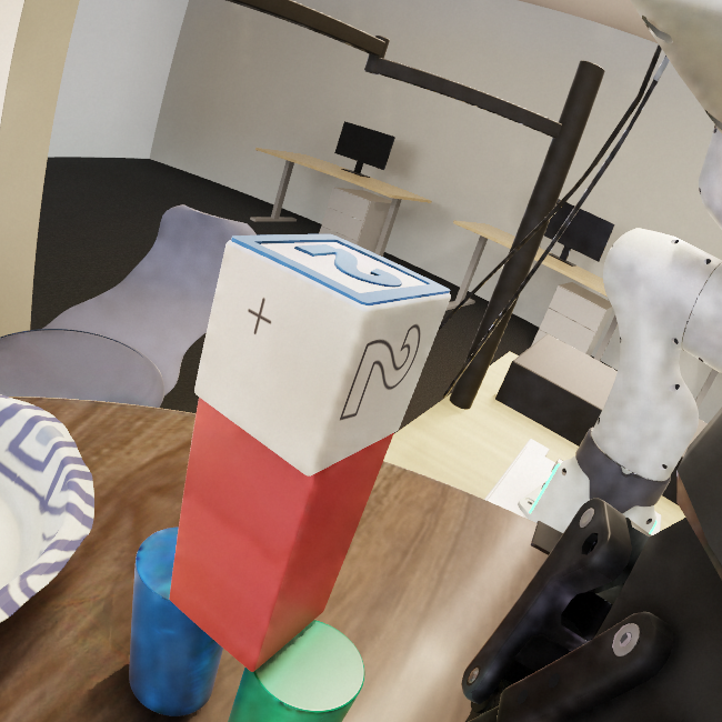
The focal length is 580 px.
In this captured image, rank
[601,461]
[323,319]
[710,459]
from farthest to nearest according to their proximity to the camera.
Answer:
[601,461], [323,319], [710,459]

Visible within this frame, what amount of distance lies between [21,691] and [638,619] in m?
0.177

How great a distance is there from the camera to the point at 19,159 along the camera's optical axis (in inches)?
55.71

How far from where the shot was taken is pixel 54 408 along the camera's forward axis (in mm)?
281

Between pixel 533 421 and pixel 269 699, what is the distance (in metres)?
1.057

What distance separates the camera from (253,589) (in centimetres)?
11.0

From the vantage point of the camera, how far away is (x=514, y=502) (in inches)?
28.33

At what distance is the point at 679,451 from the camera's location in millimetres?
576

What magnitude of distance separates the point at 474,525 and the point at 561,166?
0.747 m

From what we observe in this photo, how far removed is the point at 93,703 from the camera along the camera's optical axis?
0.486 ft

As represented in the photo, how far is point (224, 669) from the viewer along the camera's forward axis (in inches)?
7.02

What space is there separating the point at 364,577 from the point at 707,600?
184 millimetres

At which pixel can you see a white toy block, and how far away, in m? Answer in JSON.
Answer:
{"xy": [348, 358], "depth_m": 0.085}

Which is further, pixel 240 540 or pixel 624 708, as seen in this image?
pixel 240 540

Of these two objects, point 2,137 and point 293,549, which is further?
point 2,137

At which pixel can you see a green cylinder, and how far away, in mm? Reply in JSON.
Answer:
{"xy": [314, 674], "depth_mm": 124}

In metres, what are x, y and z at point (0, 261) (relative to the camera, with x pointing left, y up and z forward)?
(1.073, 0.331, 1.510)

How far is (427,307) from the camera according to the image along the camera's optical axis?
99 millimetres

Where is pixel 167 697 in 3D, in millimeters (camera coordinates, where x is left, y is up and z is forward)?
(59, -101, 148)
